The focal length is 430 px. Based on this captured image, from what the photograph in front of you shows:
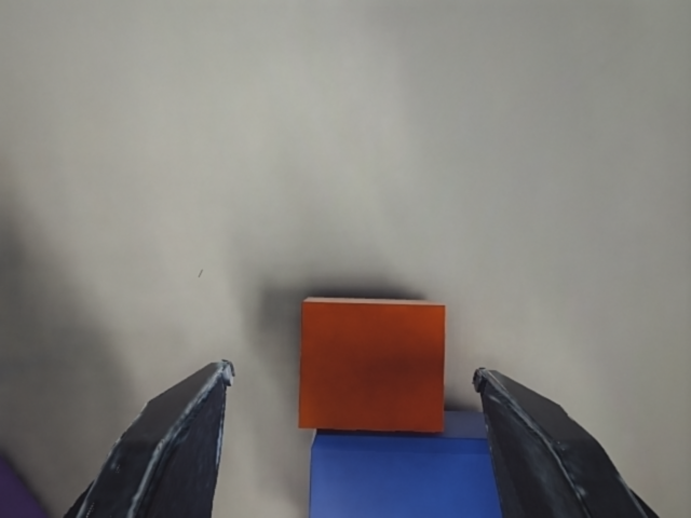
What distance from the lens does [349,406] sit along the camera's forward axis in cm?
9.5

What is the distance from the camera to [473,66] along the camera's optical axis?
10.9cm

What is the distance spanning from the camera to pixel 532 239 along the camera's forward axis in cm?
11.0

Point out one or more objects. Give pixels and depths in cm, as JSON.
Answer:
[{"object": "orange block", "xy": [404, 348], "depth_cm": 9.5}]

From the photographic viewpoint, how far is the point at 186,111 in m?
0.110

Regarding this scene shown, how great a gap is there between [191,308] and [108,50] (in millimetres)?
69

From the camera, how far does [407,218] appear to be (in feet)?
0.360

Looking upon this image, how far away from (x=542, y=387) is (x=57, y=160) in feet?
0.451

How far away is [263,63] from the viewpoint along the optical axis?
0.109 meters

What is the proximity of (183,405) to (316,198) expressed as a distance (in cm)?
6.0

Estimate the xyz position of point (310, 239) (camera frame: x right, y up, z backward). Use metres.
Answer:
(-0.009, 0.005, -0.110)

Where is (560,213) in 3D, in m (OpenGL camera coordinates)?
(0.055, 0.012, -0.110)

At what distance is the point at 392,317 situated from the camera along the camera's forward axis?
0.095 m

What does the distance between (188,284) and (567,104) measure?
107 mm

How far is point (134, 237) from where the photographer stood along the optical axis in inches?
4.35
